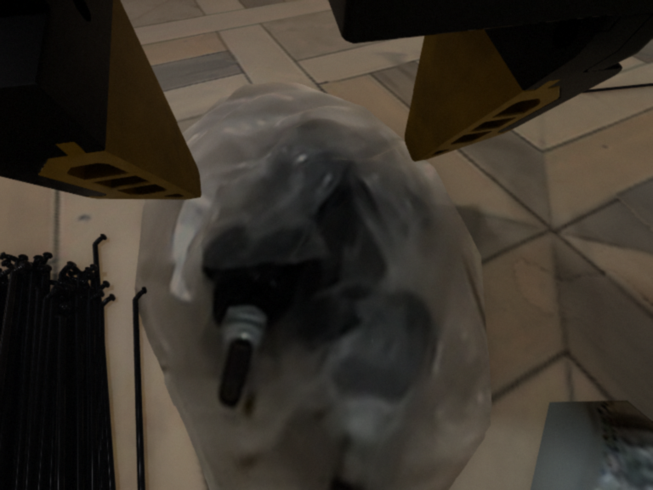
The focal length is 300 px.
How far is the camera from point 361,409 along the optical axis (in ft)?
0.374

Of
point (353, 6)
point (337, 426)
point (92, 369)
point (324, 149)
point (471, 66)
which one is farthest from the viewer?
point (324, 149)

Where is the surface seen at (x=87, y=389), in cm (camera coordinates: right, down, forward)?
(-10.5, 6.3, 13.1)

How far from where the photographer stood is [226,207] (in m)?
0.156

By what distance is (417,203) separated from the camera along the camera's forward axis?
18.1 cm

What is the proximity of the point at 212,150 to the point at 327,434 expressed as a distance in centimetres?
16.6

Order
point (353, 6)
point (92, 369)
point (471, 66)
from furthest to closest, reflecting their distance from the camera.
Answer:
point (92, 369) > point (471, 66) > point (353, 6)

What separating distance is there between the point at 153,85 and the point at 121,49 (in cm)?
1.7

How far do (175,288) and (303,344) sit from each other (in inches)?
2.88

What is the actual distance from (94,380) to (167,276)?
5.4cm

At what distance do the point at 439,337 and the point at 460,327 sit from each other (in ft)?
0.048

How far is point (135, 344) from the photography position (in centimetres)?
14.5

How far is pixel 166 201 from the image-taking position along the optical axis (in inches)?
7.35

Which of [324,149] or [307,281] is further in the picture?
[324,149]

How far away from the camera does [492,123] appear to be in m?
0.104

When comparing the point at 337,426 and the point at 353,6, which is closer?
the point at 353,6

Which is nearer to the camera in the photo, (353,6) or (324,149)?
(353,6)

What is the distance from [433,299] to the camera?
0.497ft

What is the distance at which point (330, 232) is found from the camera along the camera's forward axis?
13.7 centimetres

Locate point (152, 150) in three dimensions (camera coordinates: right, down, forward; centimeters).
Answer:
(-5.0, -2.7, 8.6)

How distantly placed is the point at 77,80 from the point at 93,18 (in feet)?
0.077

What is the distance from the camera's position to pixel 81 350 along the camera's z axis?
13.8 cm

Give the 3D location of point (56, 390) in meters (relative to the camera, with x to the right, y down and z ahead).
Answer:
(-0.112, 0.061, 0.125)
